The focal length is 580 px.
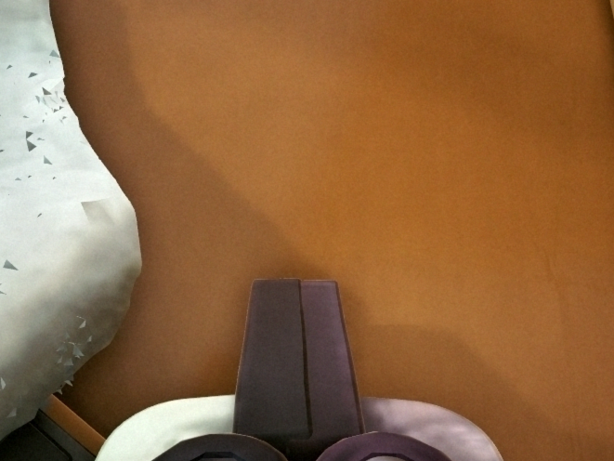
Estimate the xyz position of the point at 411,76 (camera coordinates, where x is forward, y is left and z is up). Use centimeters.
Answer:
(13.9, -2.5, 3.7)

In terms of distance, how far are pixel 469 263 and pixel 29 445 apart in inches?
3.54

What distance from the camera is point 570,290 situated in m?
0.13

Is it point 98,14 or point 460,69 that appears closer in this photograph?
point 98,14

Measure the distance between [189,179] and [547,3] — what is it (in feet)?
0.40

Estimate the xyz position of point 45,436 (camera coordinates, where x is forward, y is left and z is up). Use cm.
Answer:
(6.2, 2.8, -2.2)

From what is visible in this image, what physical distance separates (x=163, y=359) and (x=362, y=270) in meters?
0.04

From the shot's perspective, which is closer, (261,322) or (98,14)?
(261,322)

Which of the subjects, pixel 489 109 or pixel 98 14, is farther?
pixel 489 109

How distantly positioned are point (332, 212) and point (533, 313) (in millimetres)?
47

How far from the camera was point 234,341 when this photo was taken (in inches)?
3.96

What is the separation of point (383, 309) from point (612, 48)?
113 millimetres

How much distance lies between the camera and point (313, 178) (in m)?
0.12

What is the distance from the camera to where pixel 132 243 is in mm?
66

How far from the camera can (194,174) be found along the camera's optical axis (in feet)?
0.37

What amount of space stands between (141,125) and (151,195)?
1.5cm

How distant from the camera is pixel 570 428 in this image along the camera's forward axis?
11.4 centimetres

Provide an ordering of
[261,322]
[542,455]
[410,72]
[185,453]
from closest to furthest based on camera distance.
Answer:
[185,453] < [261,322] < [542,455] < [410,72]

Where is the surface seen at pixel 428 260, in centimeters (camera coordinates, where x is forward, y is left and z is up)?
(12.0, -2.5, -0.6)

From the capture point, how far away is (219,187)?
0.11 m

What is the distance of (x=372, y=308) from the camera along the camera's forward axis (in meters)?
0.11

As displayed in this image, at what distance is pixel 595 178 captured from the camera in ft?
0.47

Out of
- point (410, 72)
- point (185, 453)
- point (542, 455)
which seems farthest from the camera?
point (410, 72)
